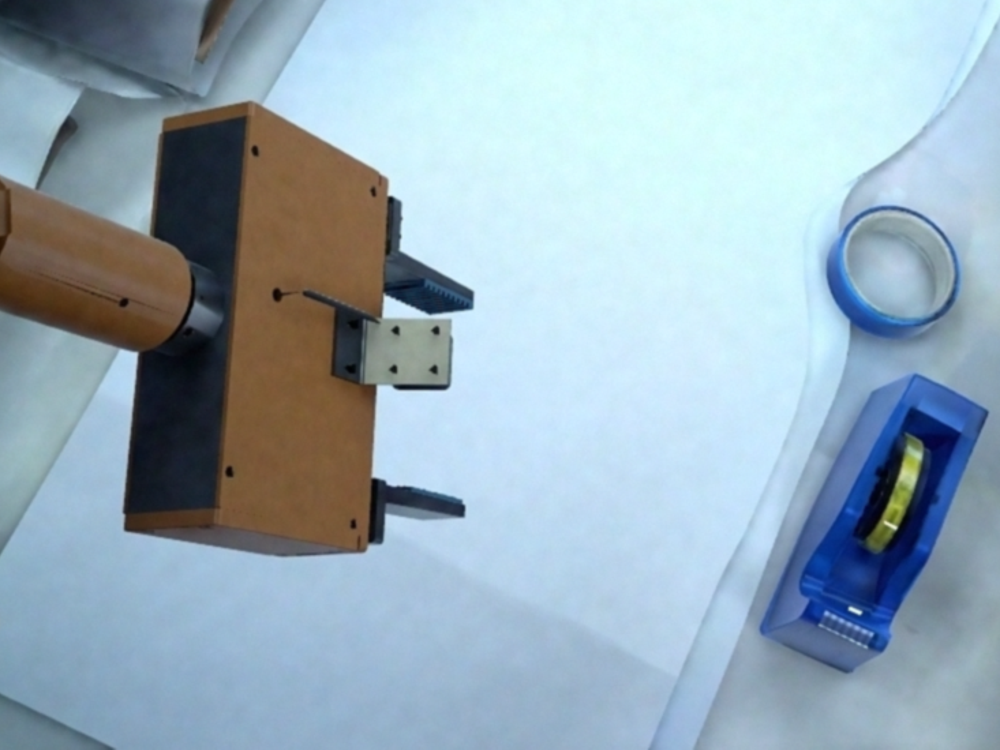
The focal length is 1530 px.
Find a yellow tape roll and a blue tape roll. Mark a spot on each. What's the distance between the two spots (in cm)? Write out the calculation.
Yellow tape roll: at (887, 512), depth ≈ 97.8 cm
Blue tape roll: at (838, 273), depth ≈ 108.8 cm
Gap across the image ≈ 16.0 cm
Depth gap = 108.8 - 97.8 = 11.0 cm
Distance = sqrt(gap across the image^2 + depth gap^2) = sqrt(16.0^2 + 11.0^2) = 19.4 cm
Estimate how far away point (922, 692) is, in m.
1.05
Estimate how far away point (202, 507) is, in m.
0.53
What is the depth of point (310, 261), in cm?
58.7
